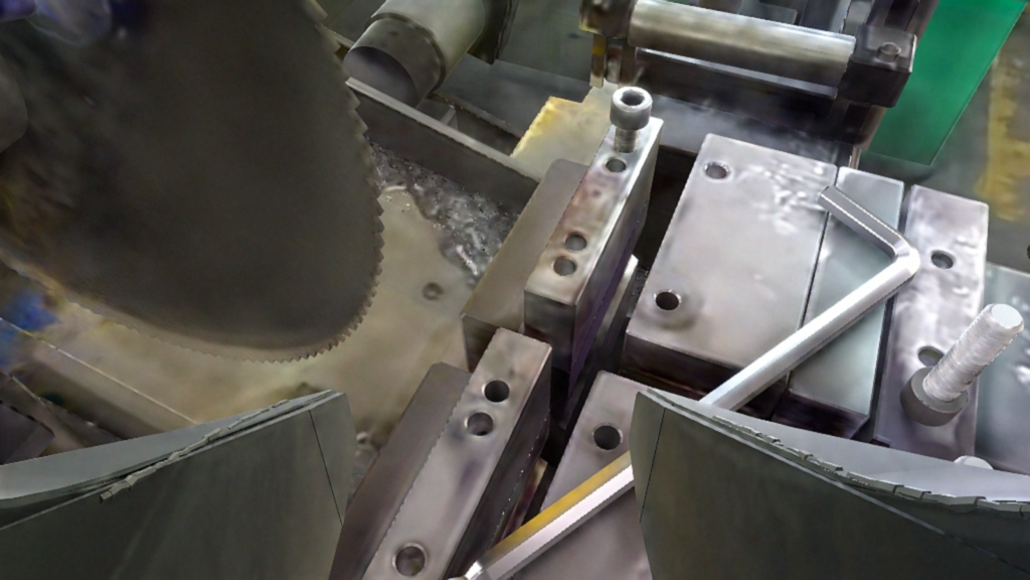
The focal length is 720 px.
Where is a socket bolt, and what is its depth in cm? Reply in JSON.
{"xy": [637, 111], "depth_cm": 27.4}
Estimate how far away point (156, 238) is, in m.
0.32
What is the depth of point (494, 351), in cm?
23.7
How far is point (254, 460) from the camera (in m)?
0.07
